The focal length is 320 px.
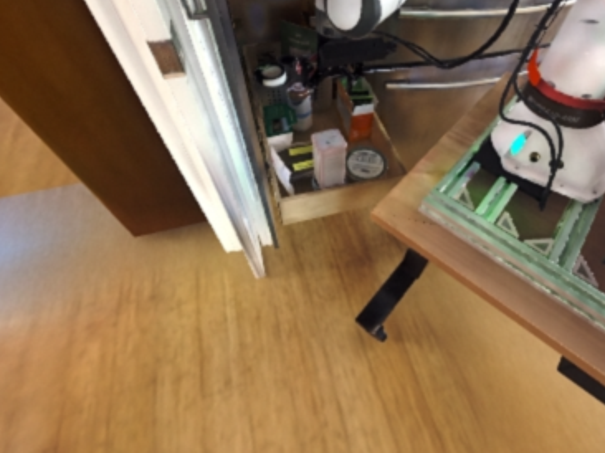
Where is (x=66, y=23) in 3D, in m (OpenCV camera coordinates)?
(-0.506, -0.450, 0.730)

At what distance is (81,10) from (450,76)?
105.5cm

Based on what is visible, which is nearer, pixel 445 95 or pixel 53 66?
pixel 53 66

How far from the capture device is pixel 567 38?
1.300 ft

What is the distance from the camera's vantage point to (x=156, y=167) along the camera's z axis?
115.0cm

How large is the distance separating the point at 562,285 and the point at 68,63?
1.110m

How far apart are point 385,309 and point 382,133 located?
615mm

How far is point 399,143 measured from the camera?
1305 millimetres

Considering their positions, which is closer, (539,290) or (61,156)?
(539,290)

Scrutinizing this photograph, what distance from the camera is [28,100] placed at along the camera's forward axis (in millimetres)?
866

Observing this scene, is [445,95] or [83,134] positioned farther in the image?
[445,95]

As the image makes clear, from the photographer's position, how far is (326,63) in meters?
0.590

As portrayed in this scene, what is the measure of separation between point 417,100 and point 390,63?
0.676 feet

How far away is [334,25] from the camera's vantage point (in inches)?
19.50

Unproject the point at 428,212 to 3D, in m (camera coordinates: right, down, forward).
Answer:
(0.228, -0.029, 0.549)

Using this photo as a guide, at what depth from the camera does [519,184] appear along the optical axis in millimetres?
539

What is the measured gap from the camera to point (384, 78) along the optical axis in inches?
40.28
